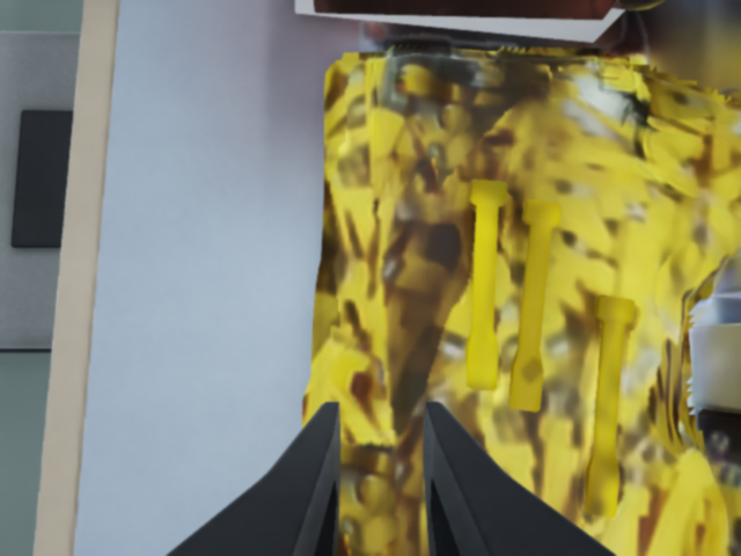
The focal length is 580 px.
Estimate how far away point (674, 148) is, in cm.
18.5
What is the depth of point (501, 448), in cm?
15.8
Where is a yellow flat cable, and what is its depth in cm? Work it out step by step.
Location: (482, 360)
Opposite edges: (483, 390), (488, 180)
Size in pixels = sqrt((488 - 483)^2 + (390 - 180)^2) = 210 px
True size ≈ 6.0 cm
Distance from the camera = focal length * true size / size in pixels = 580 * 6.0 / 210 = 16.6 cm
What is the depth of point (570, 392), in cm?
16.2
